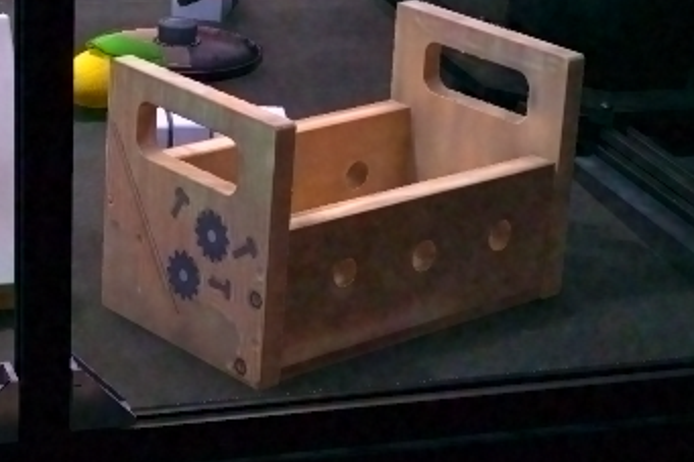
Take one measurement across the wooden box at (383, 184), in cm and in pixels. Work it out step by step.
True size ≈ 24.0 cm
Edge pixels: (103, 239), (575, 148)
Size in pixels = sqrt((575 - 103)^2 + (239 - 148)^2) = 481 px
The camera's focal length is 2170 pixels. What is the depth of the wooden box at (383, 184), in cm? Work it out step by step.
Distance = focal length * true size / size in pixels = 2170 * 24.0 / 481 = 108.3 cm
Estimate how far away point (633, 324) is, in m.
1.090
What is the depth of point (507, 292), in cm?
109.3
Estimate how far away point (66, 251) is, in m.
0.873
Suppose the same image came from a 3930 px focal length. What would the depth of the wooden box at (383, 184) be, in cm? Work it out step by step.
Distance = focal length * true size / size in pixels = 3930 * 24.0 / 481 = 196.1 cm
